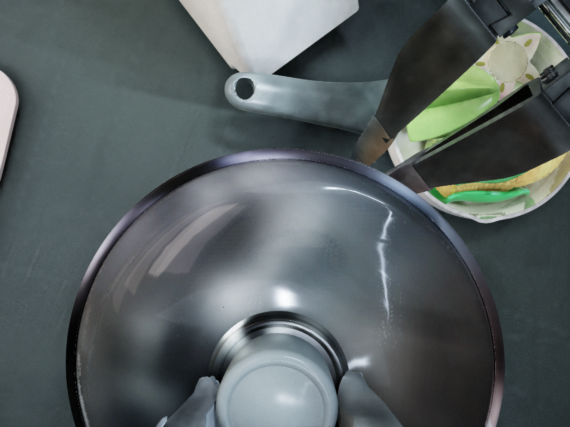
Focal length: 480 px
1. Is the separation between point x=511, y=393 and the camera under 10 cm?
No
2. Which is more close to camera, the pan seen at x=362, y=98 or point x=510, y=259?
The pan seen at x=362, y=98
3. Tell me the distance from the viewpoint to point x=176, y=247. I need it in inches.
4.6 in
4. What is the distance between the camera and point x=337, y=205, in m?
0.117 m
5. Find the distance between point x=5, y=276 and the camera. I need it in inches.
10.5 in
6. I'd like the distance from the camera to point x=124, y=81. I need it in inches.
10.9 in
